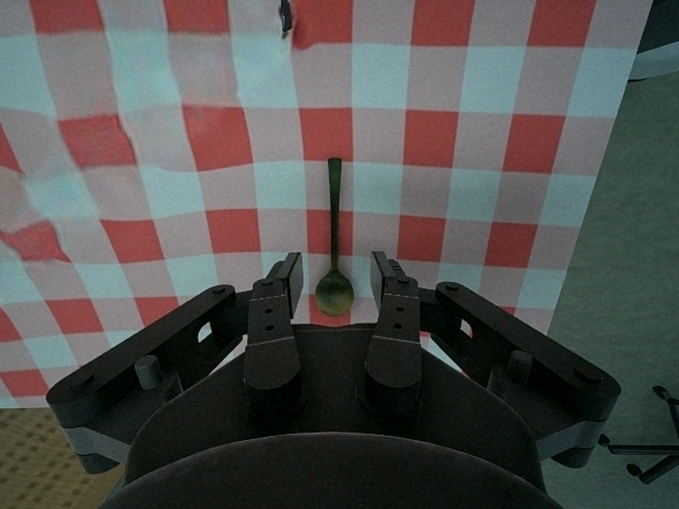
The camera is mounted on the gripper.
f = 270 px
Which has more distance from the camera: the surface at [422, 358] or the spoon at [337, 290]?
spoon at [337, 290]
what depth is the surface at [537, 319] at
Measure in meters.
0.261
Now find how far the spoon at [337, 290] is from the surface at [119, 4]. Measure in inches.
9.8
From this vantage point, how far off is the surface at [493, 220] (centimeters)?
22.3
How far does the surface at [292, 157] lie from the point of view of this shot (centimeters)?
20.5
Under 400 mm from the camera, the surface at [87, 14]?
Yes
